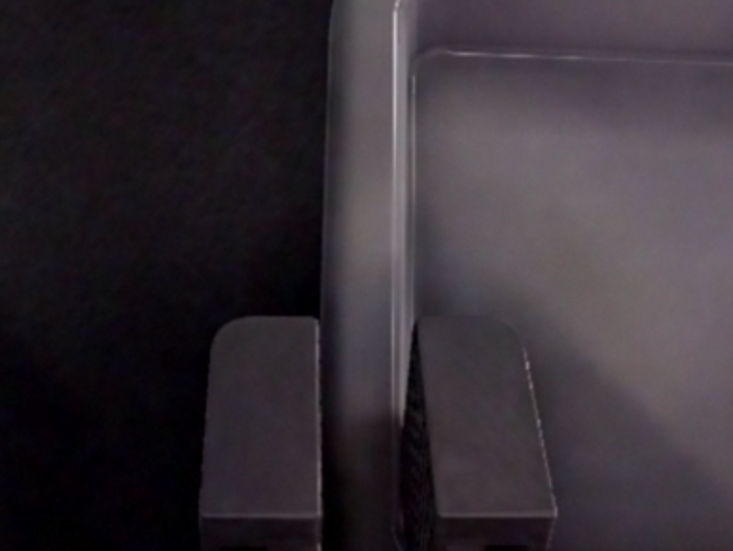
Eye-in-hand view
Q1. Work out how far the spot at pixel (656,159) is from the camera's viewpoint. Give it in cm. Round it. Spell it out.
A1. Twelve centimetres

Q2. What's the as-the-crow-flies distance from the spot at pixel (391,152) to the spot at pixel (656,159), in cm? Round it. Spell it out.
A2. Three centimetres

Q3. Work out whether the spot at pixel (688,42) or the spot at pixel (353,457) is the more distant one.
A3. The spot at pixel (688,42)

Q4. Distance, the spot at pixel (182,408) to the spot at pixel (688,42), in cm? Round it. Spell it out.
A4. Seven centimetres

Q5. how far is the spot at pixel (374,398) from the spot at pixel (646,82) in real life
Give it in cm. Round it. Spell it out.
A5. Five centimetres

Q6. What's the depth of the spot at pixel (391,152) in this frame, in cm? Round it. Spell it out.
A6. Ten centimetres

